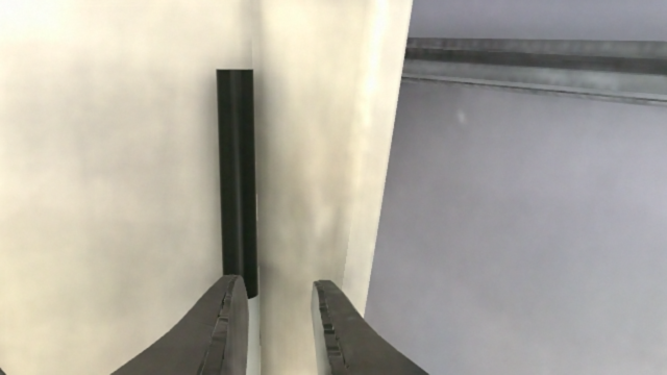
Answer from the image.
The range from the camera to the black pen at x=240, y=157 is 162 mm.
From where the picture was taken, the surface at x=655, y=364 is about 352 mm away.
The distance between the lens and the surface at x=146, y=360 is 93 mm.
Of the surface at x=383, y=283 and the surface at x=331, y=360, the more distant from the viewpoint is the surface at x=383, y=283.
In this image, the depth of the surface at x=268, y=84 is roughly 166 mm.
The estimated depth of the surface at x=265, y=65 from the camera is 166 mm.
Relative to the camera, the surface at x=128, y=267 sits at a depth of 154 mm.
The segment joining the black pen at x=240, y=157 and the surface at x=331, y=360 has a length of 75 mm.
